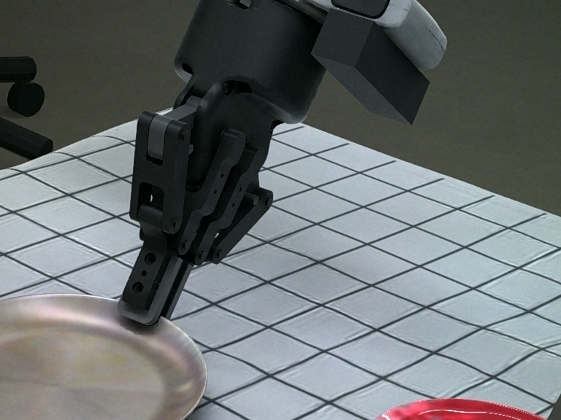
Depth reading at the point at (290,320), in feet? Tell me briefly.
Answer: About 4.2 ft.
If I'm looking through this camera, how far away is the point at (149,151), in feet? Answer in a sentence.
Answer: The camera is 3.9 ft from the point at (149,151).
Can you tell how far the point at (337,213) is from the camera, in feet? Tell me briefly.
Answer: Approximately 4.8 ft.
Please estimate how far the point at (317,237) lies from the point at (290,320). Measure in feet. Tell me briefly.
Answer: Somewhere around 0.4 ft.
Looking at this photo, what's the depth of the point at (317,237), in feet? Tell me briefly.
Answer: Close to 4.6 ft.
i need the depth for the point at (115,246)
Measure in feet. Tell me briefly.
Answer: Around 4.4 ft.
